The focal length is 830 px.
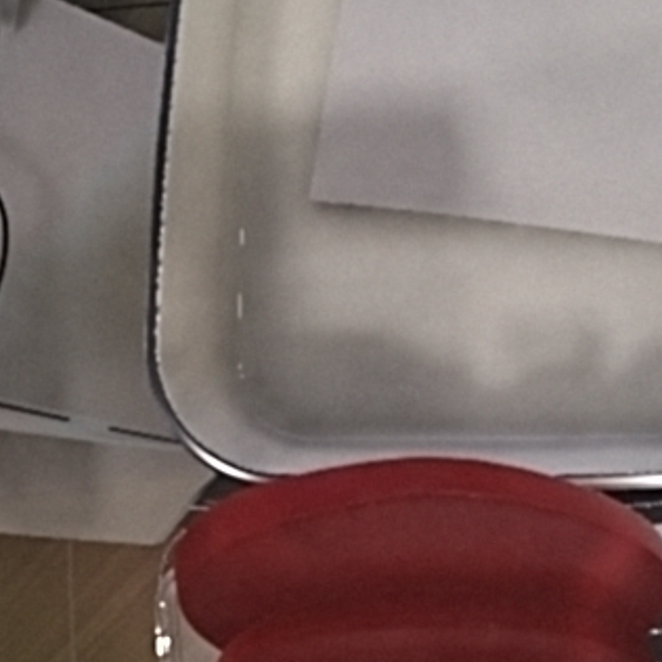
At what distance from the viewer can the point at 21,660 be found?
1090mm

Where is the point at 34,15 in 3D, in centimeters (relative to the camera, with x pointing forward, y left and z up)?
(58.8, 23.4, 24.4)

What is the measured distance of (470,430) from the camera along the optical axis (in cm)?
18.2

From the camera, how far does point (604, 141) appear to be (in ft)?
0.59

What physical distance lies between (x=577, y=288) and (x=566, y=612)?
8.5cm

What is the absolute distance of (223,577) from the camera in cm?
12.2

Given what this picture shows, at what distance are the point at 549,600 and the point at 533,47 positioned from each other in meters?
0.13

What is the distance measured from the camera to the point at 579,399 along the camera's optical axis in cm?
17.8

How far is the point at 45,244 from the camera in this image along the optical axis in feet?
1.98

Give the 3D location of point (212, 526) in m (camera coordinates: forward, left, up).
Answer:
(0.118, 0.018, -0.028)

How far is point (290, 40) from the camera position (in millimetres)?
205

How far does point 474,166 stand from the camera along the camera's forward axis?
0.614 ft

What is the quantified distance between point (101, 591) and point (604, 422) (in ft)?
3.39

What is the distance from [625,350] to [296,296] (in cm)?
7.7

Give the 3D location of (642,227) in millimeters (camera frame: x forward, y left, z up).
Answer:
(177, -70, 24)

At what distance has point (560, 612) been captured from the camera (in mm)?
117
